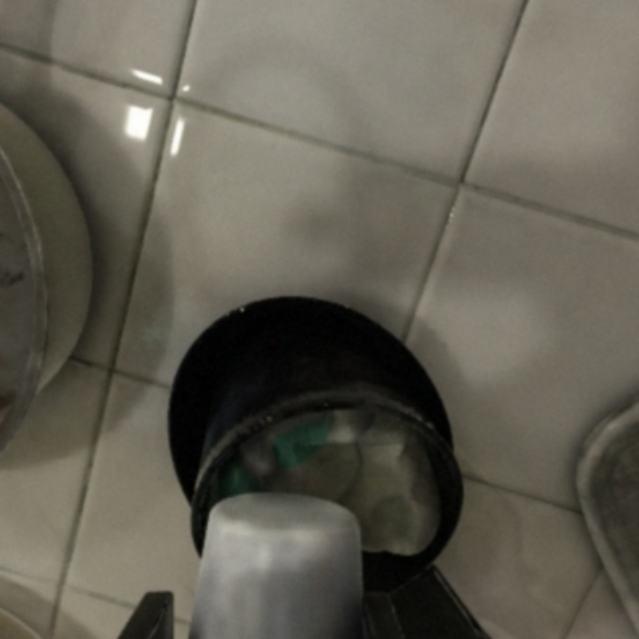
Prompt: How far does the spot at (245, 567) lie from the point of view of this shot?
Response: ~4.2in.

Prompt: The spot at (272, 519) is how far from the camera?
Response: ~4.6in.

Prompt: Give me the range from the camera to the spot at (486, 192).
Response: ~7.6in.

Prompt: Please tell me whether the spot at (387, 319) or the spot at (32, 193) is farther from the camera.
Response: The spot at (387, 319).

